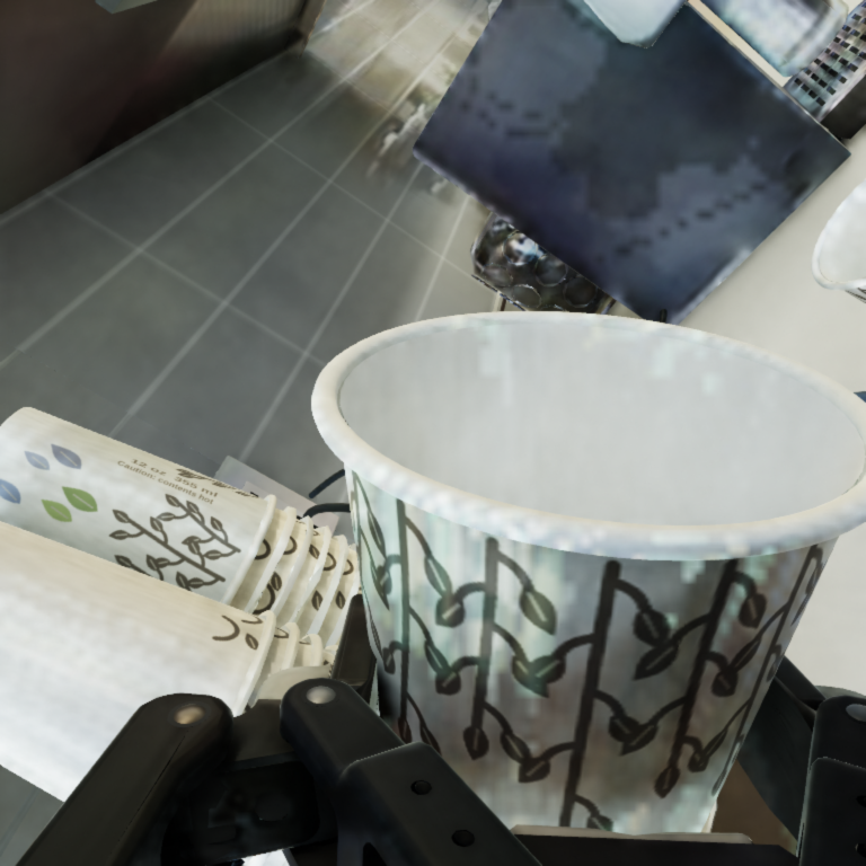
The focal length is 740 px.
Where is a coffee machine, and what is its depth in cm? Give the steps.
Location: (687, 142)
Endpoints: (482, 30), (769, 234)
Size in the image = √((769 − 482)² + (234 − 30)²) = 352 px
True size ≈ 32.7 cm
Distance from the camera = focal length × true size / size in the image = 740 × 32.7 / 352 = 68.7 cm
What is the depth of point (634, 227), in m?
0.722
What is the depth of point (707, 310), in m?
0.737
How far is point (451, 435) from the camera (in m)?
0.159
